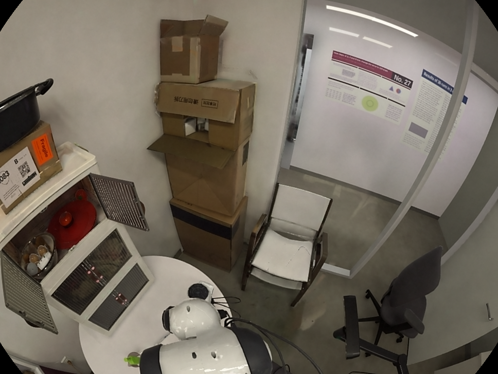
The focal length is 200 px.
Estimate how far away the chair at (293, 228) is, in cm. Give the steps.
Real size ≈ 66.7 cm
Edge pixels: (278, 277), (306, 190)
Apparent size = √((306 - 278)² + (277 - 190)²) = 91 px
Distance from the camera = focal length × real size / apparent size = 200 × 66.7 / 91 = 146.6 cm
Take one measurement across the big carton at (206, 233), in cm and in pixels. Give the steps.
Real size ≈ 62.3 cm
Edge pixels: (178, 234), (244, 232)
Apparent size = √((244 - 178)² + (234 - 232)²) = 66 px
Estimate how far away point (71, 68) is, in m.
0.499
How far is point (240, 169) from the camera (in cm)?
133.0
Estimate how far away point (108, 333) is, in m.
0.667
